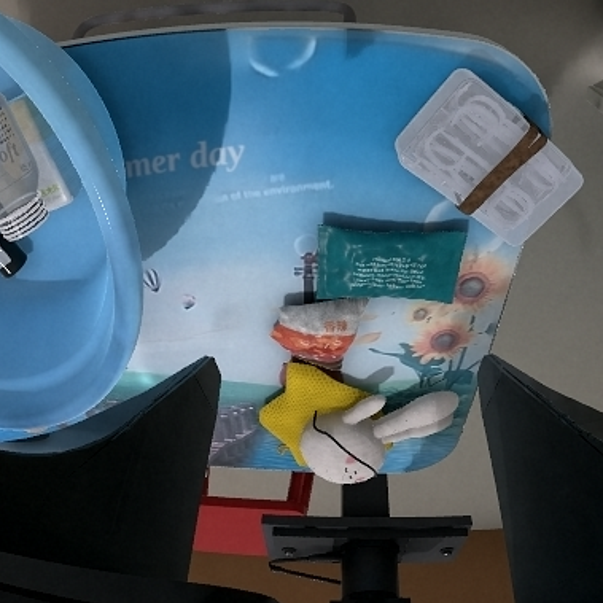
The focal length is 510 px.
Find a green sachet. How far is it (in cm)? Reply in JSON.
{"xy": [389, 261], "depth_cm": 28.1}
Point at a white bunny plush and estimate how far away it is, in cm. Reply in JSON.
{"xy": [319, 419], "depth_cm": 37.7}
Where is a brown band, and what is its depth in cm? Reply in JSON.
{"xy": [490, 182], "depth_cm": 23.4}
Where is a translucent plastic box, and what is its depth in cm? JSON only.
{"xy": [454, 115], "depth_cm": 21.3}
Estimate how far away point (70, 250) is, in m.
0.285
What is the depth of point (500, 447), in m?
0.130
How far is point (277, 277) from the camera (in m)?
0.309
